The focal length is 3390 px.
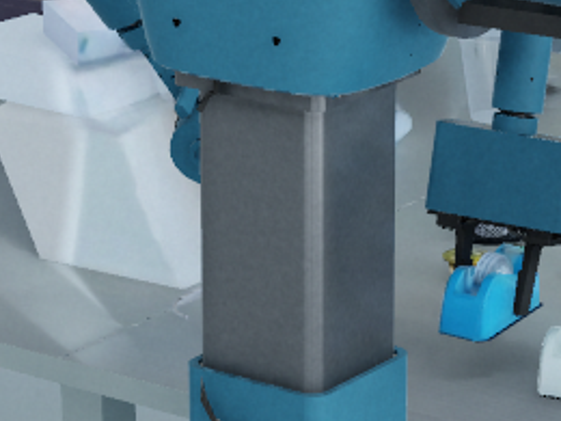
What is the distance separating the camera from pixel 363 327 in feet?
9.30

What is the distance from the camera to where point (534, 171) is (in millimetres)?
3098

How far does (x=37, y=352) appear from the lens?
3.18m

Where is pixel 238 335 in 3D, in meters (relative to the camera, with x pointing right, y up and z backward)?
(-0.035, -0.104, -2.826)

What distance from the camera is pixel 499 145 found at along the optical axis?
3112 mm

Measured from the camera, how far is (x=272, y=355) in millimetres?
2809

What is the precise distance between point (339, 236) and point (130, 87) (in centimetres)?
86.7

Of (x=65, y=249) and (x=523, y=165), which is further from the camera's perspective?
(x=65, y=249)

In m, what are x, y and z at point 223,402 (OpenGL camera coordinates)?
(-0.048, -0.161, -2.843)

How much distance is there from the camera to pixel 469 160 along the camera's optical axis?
3126 millimetres

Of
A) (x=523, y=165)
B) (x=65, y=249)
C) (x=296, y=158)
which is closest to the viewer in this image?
(x=296, y=158)

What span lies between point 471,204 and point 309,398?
1.329ft

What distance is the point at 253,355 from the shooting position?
2.82 m

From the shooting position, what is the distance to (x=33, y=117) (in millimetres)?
3552

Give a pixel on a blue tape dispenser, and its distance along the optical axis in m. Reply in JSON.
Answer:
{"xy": [495, 318], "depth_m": 3.109}

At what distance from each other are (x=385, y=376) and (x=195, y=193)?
65.6 cm

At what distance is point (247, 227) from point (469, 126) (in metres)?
0.40

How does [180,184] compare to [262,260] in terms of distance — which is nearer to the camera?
[262,260]
